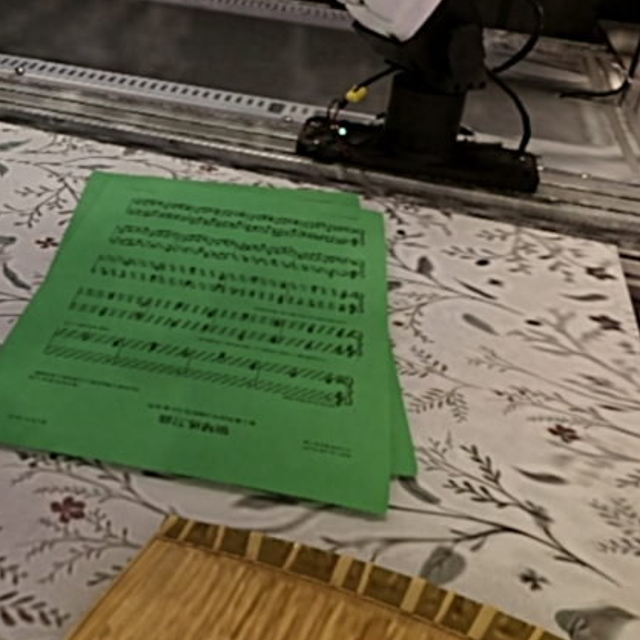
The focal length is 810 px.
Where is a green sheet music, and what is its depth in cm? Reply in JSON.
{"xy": [272, 395], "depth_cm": 42.4}
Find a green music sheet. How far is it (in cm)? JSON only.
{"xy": [398, 448], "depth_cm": 39.8}
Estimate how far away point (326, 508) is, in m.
0.36
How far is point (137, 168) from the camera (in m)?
0.66
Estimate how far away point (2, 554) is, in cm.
33.2
